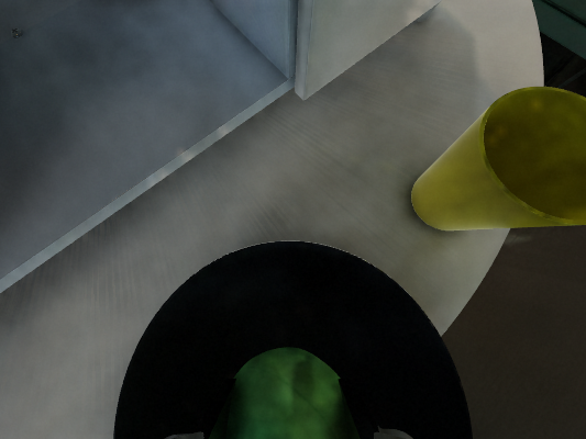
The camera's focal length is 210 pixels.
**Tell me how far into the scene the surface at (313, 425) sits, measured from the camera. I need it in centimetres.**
The camera sees the surface at (313, 425) at a depth of 8.0 centimetres.

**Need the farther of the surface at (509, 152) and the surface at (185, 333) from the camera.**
Comparing how far the surface at (509, 152) and the surface at (185, 333) are from the camera, the farther is the surface at (509, 152).

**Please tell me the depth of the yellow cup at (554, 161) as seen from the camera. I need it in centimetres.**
In this image, the depth of the yellow cup at (554, 161) is roughly 14.3 centimetres.

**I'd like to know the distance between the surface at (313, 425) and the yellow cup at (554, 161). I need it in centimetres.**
The surface at (313, 425) and the yellow cup at (554, 161) sit about 20.4 centimetres from each other.

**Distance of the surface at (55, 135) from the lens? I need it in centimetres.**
Along the camera's viewing axis, the surface at (55, 135) is 11.8 centimetres out.

